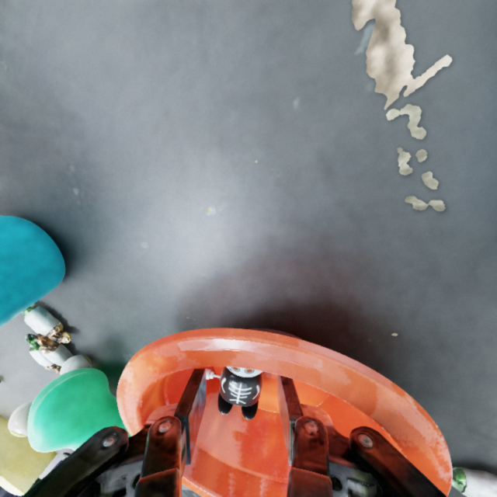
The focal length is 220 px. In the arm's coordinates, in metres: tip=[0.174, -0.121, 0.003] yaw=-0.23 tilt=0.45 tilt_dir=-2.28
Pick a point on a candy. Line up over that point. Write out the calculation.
Candy: at (48, 347)
Where the gripper would land: (243, 376)
Gap right in the image: about -0.186 m
Gap up in the image: about -0.035 m (measured in the arm's xy plane; from this camera angle, the point appears above the landing spot)
Image right, in the arm's axes = (cos(yaw), sin(yaw)) = (cos(-0.23), sin(-0.23)) = (0.974, -0.228)
Image up, in the arm's axes = (-sin(yaw), cos(yaw)) = (0.228, 0.974)
Move = gap right * image right + gap up * image up = -0.186 * (0.974, -0.228) + (-0.035) * (0.228, 0.974) = (-0.189, 0.008) m
Goal = tip + move = (0.174, -0.121) + (-0.189, 0.008) = (-0.015, -0.113) m
Distance to move = sqrt((-0.189)^2 + 0.008^2) = 0.189 m
Lined up already (within 0.02 m)? 0.189 >= 0.02, so no
